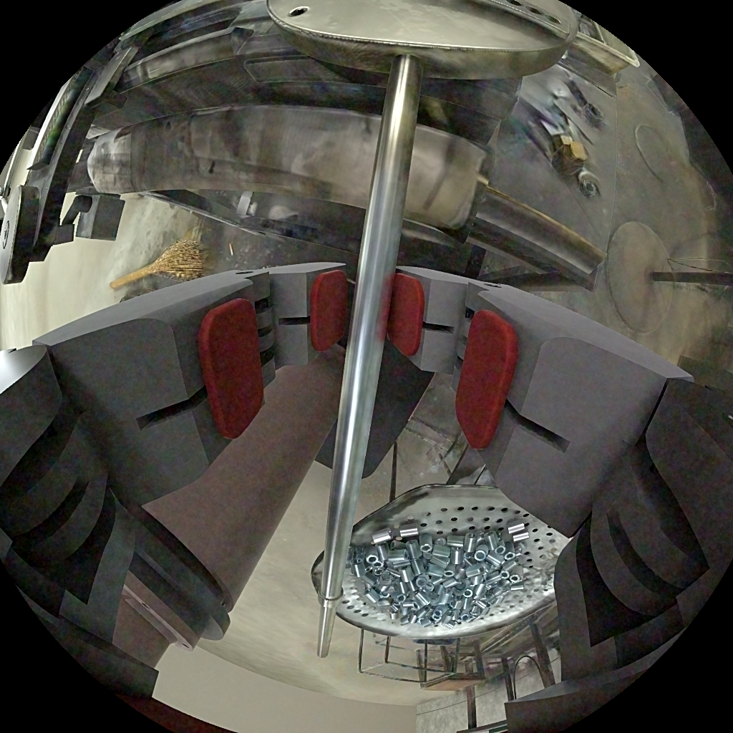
Measured from the camera, the point at <686, 353> sits behind the long silver rod at <357, 393> by 641mm.
The camera is separated from the point at <422, 127> by 158mm.
From where the picture was taken, the point at <426, 185> is about 190mm away.
The depth of the point at <303, 152> minus the depth of the point at <361, 328> comes out to 77mm.
Comparing how far the dark grey box at <92, 221> and the point at <353, 480> are from the camera, the nearer is the point at <353, 480>.
The point at <673, 318> appears at a camera distance of 744mm.
